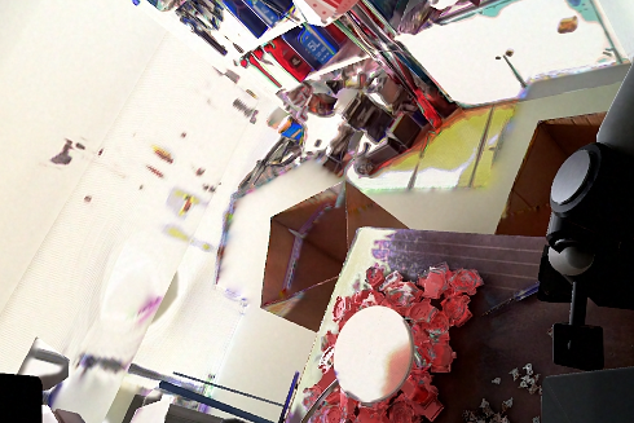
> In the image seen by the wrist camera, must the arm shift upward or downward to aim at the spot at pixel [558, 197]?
Up.
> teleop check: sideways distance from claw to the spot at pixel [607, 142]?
8.6 inches to the right.
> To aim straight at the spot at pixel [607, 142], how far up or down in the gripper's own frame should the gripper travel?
3.6 inches up.
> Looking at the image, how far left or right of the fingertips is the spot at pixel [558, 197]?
7.5 inches to the right.
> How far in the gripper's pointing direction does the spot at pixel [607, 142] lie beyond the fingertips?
About 10.9 inches.
